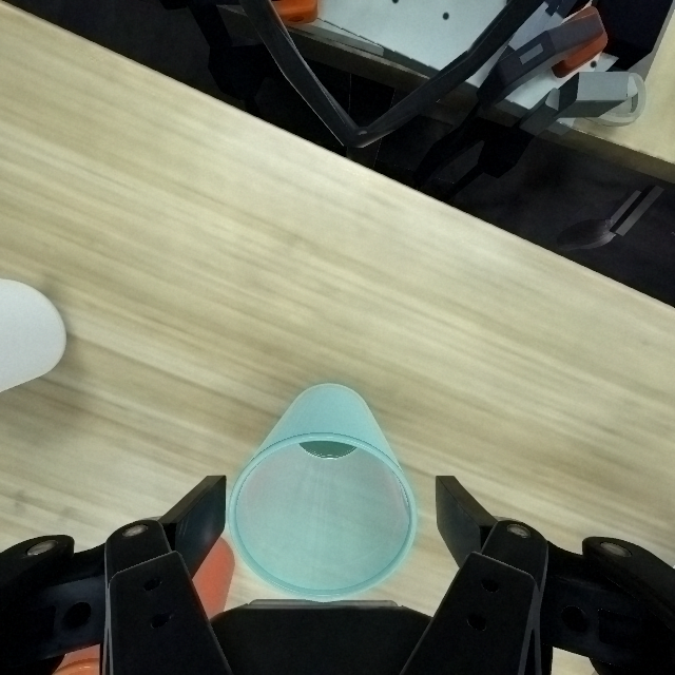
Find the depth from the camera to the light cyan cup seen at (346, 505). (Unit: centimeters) 15.9
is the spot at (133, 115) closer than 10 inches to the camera yes
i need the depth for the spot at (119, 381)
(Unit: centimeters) 19.1
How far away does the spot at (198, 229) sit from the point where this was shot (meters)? 0.173
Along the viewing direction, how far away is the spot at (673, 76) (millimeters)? 237
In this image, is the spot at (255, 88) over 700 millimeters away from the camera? no
